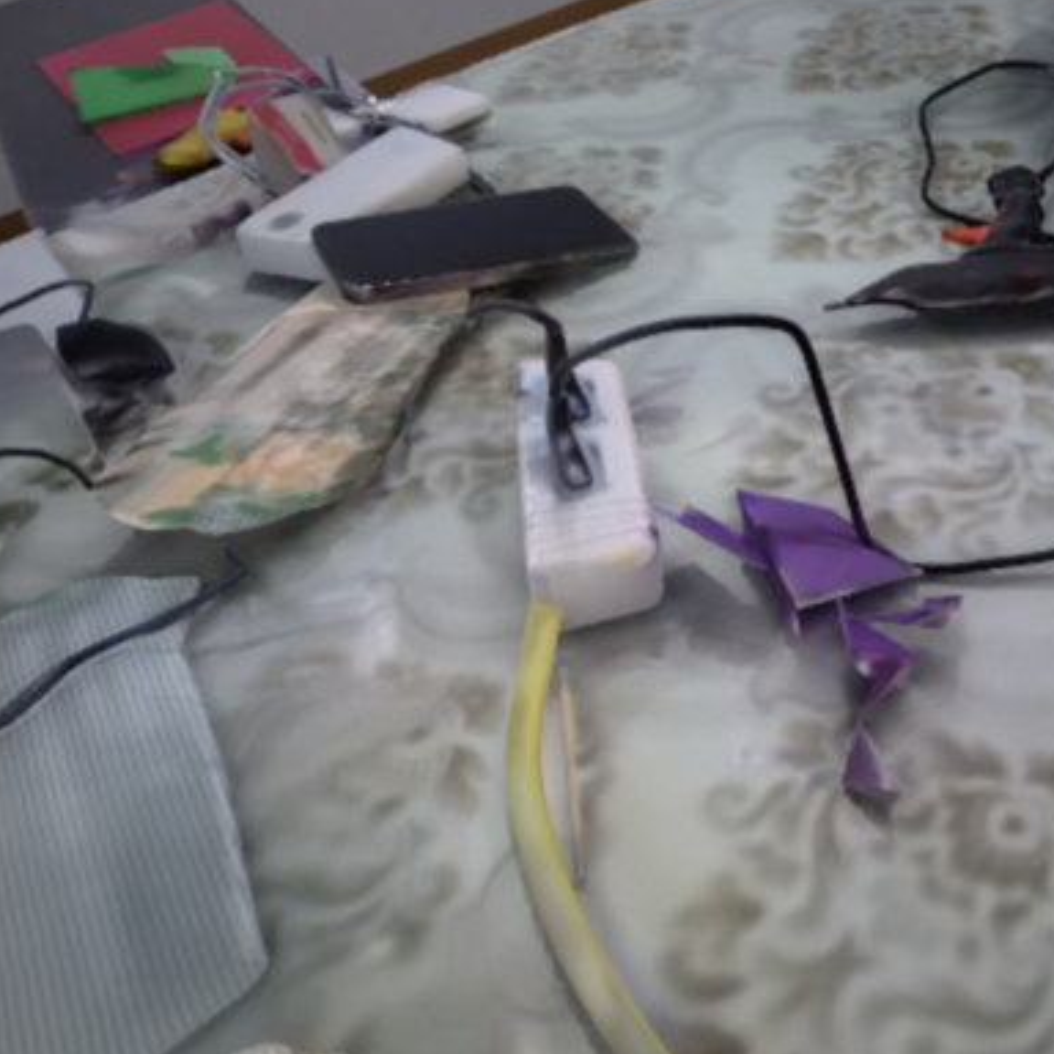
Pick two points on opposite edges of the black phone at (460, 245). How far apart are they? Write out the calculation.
True size ≈ 17.2 cm
Edge pixels: (324, 267), (614, 221)
Size in pixels = sqrt((614 - 324)^2 + (267 - 221)^2) = 294 px
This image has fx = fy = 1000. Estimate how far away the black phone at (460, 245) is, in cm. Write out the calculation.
Distance from the camera = focal length * true size / size in pixels = 1000 * 17.2 / 294 = 58.5 cm
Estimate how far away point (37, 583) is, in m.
0.464
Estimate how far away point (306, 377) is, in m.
0.499
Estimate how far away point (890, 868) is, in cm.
32.1
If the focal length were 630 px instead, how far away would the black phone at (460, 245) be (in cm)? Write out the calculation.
Distance from the camera = focal length * true size / size in pixels = 630 * 17.2 / 294 = 36.9 cm
